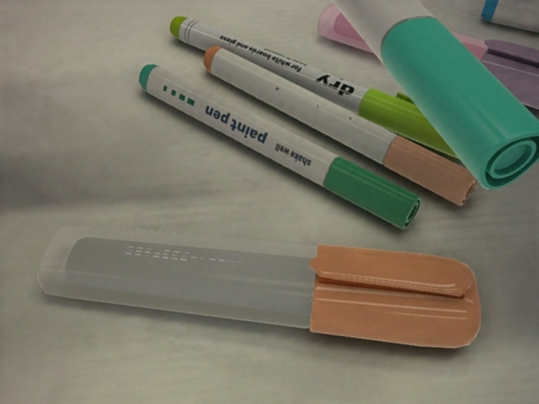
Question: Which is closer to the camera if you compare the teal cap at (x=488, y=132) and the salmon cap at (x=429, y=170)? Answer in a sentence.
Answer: The closer one is the teal cap.

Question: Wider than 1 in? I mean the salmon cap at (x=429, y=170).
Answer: Nope

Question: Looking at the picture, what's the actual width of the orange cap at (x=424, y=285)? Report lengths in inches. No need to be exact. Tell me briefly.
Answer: About 1 in across.

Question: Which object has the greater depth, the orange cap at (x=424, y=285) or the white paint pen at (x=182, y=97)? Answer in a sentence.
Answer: It's the white paint pen.

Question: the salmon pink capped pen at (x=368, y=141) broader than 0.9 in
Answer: Nope

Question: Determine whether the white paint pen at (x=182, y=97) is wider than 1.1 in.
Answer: Nope

